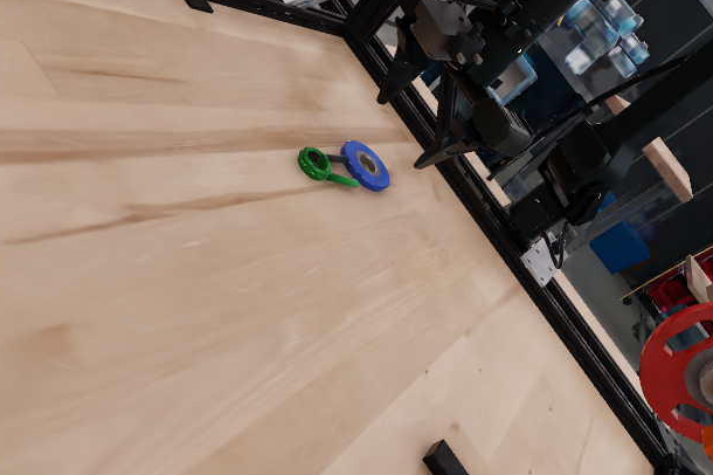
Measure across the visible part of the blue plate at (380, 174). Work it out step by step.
Physical size ≈ 6.3 cm
Edges: (343, 145), (386, 188)
Apparent size = √((386 - 343)² + (188 - 145)²) = 61 px
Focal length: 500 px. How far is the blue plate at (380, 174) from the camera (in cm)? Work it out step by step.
Distance from the camera = focal length × physical size / apparent size = 500 × 6.3 / 61 = 51.6 cm
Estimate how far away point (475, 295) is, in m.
0.571
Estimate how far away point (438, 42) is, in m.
0.391
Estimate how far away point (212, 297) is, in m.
0.317
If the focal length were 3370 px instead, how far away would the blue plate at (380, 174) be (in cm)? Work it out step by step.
Distance from the camera = focal length × physical size / apparent size = 3370 × 6.3 / 61 = 348.0 cm
